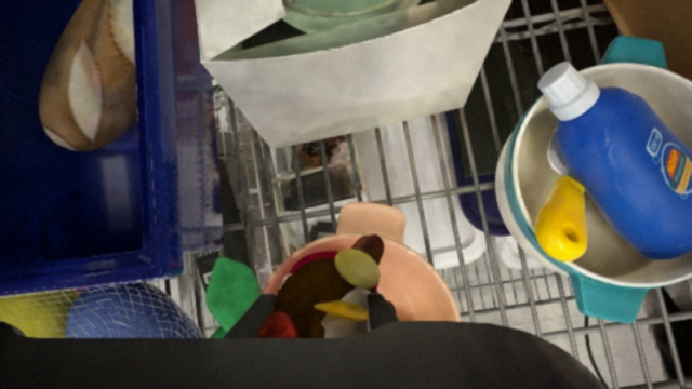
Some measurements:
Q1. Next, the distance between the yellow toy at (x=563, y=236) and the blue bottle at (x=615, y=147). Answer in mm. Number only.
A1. 54

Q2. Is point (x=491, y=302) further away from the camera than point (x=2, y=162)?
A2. yes

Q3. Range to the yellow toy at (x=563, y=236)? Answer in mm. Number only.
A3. 240

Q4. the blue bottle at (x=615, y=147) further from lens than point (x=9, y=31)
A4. no

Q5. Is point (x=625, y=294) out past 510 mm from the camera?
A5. no

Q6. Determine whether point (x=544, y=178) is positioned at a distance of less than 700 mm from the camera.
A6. yes

